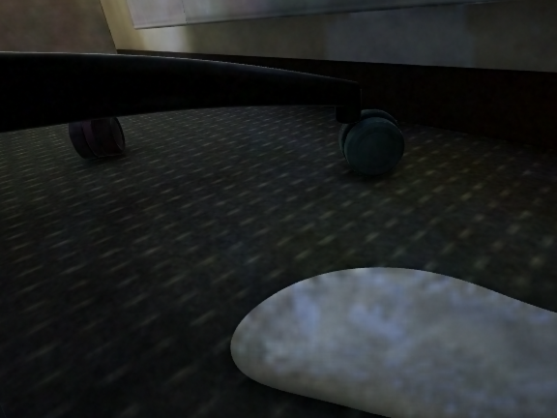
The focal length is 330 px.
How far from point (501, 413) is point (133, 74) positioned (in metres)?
0.264

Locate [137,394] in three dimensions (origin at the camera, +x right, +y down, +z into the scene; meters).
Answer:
(-0.071, 0.095, 0.176)

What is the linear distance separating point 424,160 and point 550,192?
0.127 m

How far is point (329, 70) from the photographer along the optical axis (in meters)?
0.583

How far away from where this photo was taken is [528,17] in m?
0.338

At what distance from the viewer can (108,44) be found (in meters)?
1.091

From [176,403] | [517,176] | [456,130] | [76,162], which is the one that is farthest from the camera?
[76,162]

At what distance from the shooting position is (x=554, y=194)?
0.284 meters

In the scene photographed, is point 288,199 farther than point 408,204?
Yes

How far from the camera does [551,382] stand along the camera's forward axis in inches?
5.41

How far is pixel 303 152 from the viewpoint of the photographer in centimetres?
43.9

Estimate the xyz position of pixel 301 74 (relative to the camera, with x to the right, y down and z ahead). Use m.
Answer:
(0.020, -0.112, 0.277)

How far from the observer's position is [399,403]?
0.140 meters

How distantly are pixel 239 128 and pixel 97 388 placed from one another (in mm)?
448

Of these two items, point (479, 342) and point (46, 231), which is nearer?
point (479, 342)

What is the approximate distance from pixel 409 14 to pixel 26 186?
54.5cm

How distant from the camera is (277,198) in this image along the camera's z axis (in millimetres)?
338

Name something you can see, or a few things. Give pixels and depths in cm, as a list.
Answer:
- black office chair (101, 93): 21.2 cm
